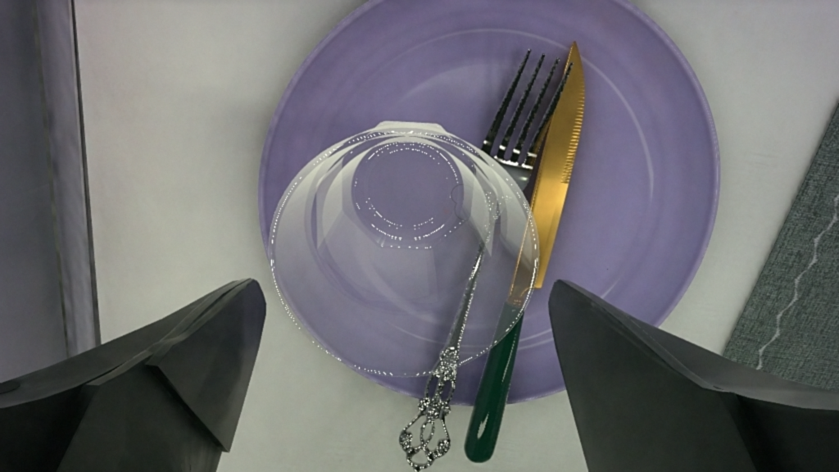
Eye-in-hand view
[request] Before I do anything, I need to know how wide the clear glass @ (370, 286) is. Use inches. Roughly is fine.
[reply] 3
